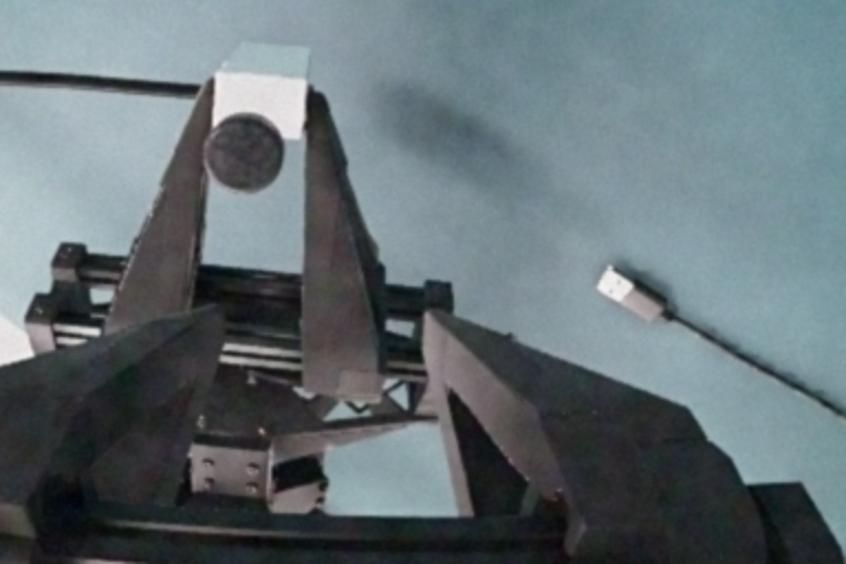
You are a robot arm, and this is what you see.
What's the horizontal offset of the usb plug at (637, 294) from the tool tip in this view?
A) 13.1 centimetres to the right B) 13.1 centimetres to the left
A) 13.1 centimetres to the right
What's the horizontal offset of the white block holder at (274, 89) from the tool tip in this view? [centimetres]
1.4 centimetres to the left
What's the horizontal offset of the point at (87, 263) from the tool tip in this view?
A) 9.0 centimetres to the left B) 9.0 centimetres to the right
A) 9.0 centimetres to the left
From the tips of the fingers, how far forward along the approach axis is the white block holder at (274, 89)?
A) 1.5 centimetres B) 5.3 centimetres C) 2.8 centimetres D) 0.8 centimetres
B) 5.3 centimetres
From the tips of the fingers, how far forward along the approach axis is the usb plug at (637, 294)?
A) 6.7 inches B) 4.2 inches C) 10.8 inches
B) 4.2 inches
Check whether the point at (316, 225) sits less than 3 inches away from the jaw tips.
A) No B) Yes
B) Yes
